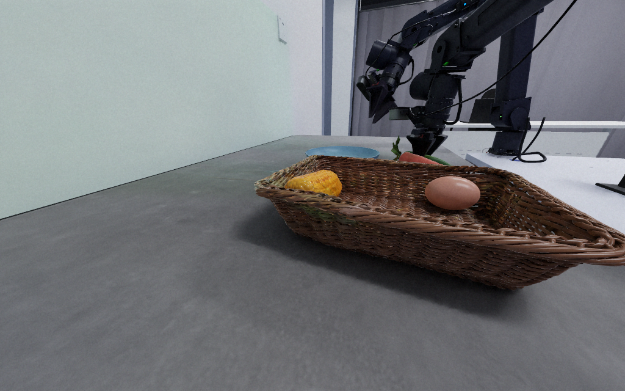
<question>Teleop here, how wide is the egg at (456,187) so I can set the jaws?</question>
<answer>4.2 cm</answer>
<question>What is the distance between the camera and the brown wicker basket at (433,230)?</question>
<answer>13.4 cm</answer>
